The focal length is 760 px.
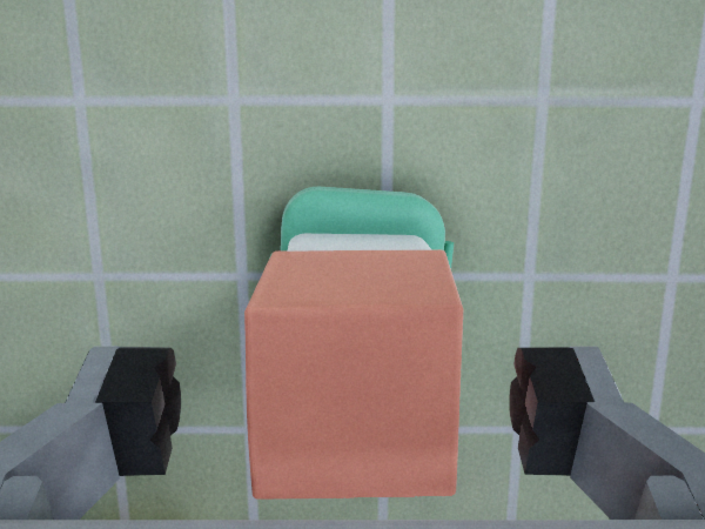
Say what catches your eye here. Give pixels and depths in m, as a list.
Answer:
- orange block (369, 343): 0.119 m

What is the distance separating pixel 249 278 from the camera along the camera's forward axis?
0.205m

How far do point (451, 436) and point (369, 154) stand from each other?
9.1 centimetres

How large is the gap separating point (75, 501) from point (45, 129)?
104 millimetres

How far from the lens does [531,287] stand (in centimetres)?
20.7

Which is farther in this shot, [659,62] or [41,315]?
[41,315]

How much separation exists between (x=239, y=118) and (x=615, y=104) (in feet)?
0.312

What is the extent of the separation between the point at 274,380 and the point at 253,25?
0.331ft

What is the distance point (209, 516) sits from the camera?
0.229 metres

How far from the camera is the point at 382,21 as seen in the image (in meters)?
0.185

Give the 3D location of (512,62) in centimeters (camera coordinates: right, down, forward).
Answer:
(4.0, -5.0, 18.8)

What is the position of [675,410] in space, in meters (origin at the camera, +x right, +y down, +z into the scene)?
(0.093, 0.042, 0.218)

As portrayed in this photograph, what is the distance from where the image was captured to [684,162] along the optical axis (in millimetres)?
196

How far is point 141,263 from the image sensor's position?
204mm

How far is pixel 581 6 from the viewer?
0.603 ft

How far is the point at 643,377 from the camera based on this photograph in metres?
0.215

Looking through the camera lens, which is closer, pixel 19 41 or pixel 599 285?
pixel 19 41
